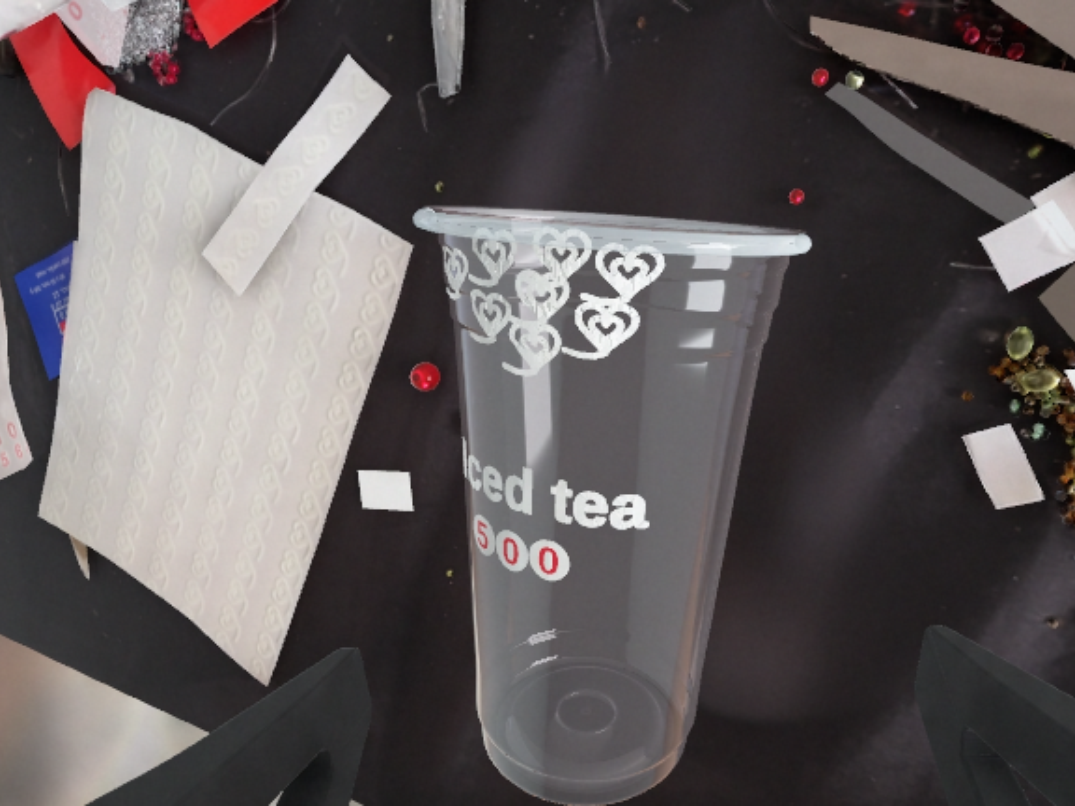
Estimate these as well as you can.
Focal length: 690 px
<question>Which is farther away in this picture, the white strip at (x=355, y=88) or the blue card at (x=36, y=293)?
(A) the blue card (B) the white strip</question>
<answer>(A) the blue card</answer>
<question>Who's farther from the camera here, the off-white patterned sheet at (x=265, y=377) or the clear plastic cup at (x=656, y=368)?
(A) the clear plastic cup (B) the off-white patterned sheet</question>
<answer>(B) the off-white patterned sheet</answer>
<question>Okay, and how long is the white strip at (x=355, y=88)?
(A) 9 centimetres (B) 5 centimetres (C) 18 centimetres</question>
<answer>(A) 9 centimetres</answer>
